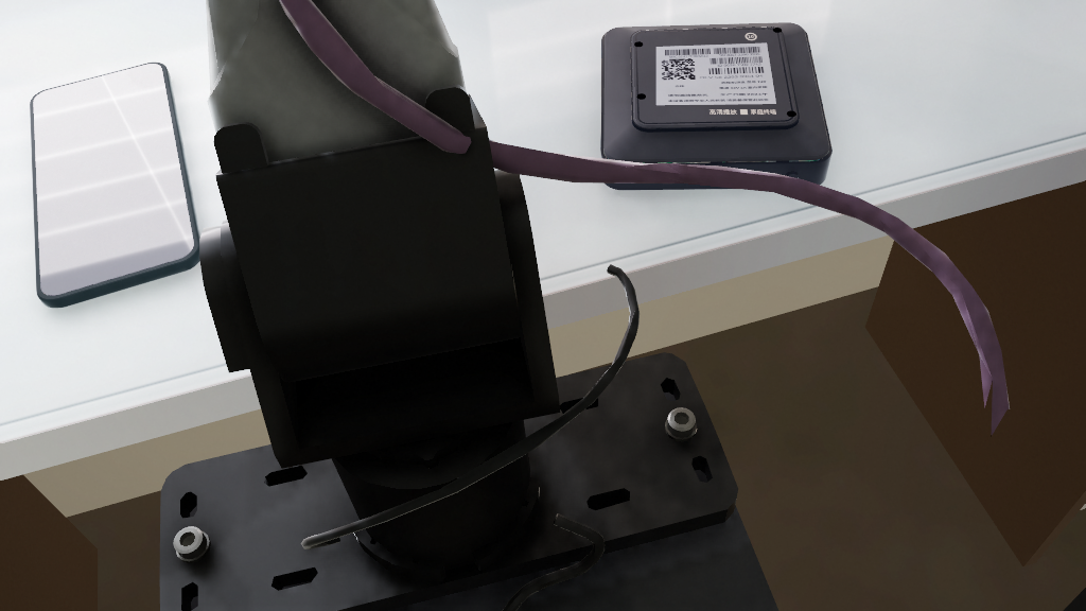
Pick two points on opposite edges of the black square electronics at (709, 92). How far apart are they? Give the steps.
True size ≈ 10.6 cm
Edge pixels: (604, 93), (817, 91)
Size in pixels = √((817 - 604)² + (93 - 91)²) = 213 px
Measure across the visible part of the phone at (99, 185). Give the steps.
True size ≈ 7.8 cm
Edge pixels: (32, 199), (188, 169)
Size in pixels = √((188 - 32)² + (199 - 169)²) = 159 px
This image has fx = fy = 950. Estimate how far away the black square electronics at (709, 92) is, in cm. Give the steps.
Distance = focal length × true size / size in pixels = 950 × 10.6 / 213 = 47.3 cm
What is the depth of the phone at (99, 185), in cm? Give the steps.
Distance = focal length × true size / size in pixels = 950 × 7.8 / 159 = 46.6 cm
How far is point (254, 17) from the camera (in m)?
0.220
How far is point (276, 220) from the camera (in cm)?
23.2
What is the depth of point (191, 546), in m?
0.321
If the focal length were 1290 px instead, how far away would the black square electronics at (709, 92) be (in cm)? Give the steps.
Distance = focal length × true size / size in pixels = 1290 × 10.6 / 213 = 64.2 cm
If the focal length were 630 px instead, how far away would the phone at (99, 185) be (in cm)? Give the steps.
Distance = focal length × true size / size in pixels = 630 × 7.8 / 159 = 30.9 cm
